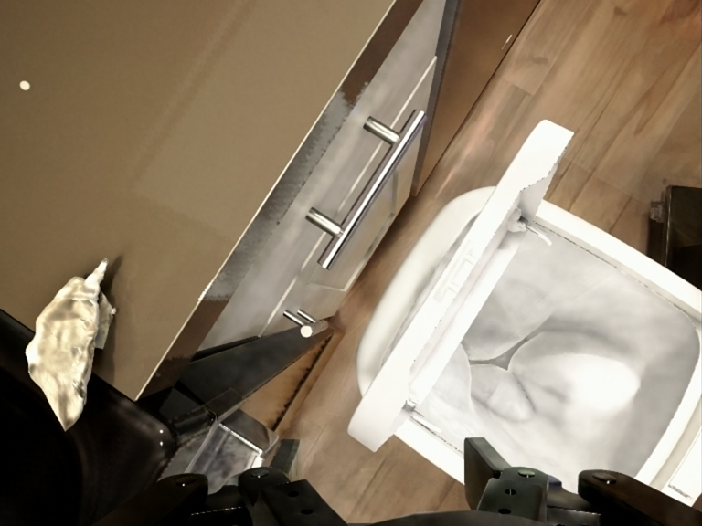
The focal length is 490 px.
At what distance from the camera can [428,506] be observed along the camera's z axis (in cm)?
107.6

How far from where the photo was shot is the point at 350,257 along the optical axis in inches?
29.84

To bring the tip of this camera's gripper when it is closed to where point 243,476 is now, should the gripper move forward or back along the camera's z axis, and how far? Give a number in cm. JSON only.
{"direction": "back", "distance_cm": 4.9}

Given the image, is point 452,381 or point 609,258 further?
point 452,381

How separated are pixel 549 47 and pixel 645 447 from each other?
0.920 m

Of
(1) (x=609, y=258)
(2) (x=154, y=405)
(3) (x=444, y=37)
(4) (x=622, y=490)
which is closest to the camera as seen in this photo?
(4) (x=622, y=490)

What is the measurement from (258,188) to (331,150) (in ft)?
0.313

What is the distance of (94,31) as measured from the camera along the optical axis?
9.06 inches

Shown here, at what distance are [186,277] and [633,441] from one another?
24.22 inches

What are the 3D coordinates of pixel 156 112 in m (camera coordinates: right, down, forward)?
(-0.089, -0.069, 0.225)

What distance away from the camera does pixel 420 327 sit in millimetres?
296

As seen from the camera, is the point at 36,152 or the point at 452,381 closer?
the point at 36,152

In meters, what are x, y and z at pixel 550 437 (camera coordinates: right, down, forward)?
(0.306, 0.268, 0.750)

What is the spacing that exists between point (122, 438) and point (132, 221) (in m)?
0.095

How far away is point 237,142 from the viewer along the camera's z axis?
0.724 feet

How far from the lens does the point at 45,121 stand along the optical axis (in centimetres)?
22.8

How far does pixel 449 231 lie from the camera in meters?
0.546

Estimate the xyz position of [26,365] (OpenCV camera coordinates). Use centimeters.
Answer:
(-14.3, 4.5, 21.5)

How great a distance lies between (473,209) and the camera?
54.5 cm

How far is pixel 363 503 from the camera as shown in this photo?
1086mm

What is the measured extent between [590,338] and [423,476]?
1.691 feet

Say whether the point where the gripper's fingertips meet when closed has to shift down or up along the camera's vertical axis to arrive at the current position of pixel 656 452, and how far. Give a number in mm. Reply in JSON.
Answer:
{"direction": "down", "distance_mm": 133}

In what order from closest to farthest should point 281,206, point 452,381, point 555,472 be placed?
point 281,206 < point 555,472 < point 452,381

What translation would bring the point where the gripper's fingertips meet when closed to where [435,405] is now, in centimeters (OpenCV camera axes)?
(10.4, 12.1, 49.0)

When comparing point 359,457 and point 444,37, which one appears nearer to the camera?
point 444,37

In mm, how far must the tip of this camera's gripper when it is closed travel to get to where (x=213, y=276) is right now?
106

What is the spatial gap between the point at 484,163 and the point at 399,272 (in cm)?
67.0
